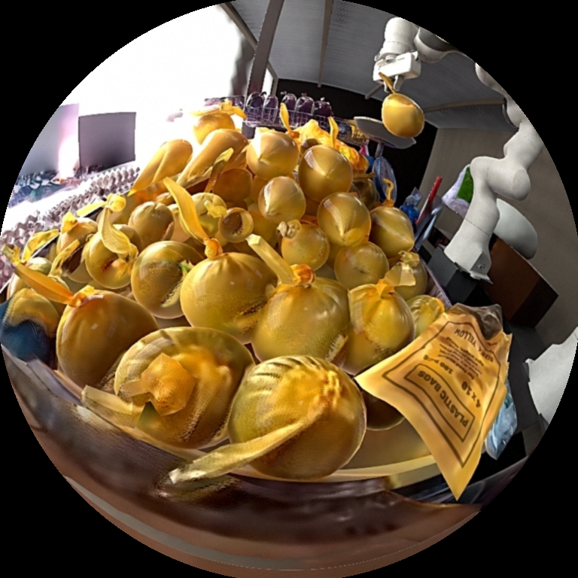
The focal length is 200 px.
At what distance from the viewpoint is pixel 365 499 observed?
2.99 inches

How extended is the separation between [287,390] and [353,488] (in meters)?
0.093

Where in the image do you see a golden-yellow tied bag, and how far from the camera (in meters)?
(400, 118), 0.320 meters

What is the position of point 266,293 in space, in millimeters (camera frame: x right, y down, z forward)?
(-26, 5, 232)

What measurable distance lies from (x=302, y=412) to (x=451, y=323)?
23.2cm

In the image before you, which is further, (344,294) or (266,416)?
(344,294)

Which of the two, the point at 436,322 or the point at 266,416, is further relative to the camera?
the point at 436,322

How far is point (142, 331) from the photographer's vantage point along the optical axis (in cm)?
16.9

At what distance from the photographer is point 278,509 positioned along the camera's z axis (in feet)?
0.214

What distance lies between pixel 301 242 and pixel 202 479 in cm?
32.5

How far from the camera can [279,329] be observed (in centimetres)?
20.8

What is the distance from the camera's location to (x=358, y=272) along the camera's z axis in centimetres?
33.7

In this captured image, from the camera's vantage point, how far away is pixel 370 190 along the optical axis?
0.579 m

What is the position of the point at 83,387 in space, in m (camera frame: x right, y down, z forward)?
(-0.202, 0.097, 0.106)

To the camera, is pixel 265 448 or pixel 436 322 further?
pixel 436 322

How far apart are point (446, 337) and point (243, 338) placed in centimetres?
25.2

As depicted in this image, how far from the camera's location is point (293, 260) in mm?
345

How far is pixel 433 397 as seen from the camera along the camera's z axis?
0.117m
